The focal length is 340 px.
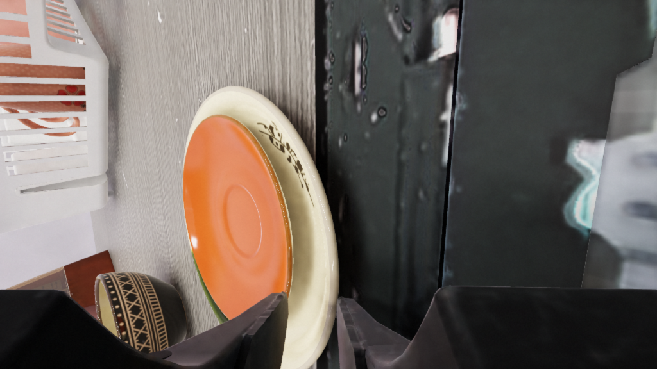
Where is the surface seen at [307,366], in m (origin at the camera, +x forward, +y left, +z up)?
(0.152, 0.009, -0.081)

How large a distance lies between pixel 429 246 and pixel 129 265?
1.647 ft

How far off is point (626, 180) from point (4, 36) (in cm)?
43.2

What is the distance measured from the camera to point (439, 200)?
11.4 cm

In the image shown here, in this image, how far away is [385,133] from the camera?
0.414 feet

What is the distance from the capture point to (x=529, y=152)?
0.088m

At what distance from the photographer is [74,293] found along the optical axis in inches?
21.17

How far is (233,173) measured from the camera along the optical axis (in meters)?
0.196

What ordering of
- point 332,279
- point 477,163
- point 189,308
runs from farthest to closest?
point 189,308, point 332,279, point 477,163

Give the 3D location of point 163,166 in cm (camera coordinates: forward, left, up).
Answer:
(31.9, 15.3, 1.6)

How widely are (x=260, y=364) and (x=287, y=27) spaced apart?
141 millimetres

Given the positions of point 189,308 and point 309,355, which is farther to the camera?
point 189,308

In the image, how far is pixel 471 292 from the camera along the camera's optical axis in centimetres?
2.7

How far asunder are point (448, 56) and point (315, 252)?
0.097m

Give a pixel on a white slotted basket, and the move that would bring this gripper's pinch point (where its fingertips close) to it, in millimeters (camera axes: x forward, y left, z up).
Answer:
(77, 187), offset (306, 314, 37)

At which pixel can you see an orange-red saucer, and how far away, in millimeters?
(215, 214), 222 millimeters

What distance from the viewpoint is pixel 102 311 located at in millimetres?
350

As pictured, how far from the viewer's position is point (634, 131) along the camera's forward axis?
0.246 ft

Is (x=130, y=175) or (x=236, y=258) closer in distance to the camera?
(x=236, y=258)
